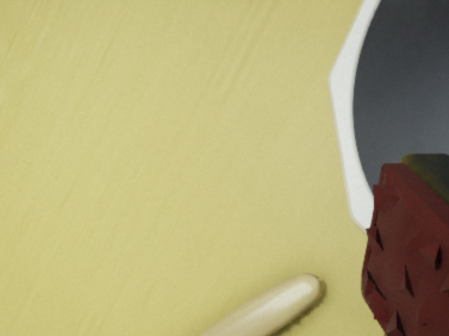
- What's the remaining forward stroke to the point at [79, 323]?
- approximately 17.8 cm
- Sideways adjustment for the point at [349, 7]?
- 7.9 cm right
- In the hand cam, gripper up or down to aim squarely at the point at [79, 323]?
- down
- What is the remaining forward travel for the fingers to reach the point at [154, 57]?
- approximately 22.4 cm
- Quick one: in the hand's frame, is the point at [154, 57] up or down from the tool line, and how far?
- 2.9 cm down
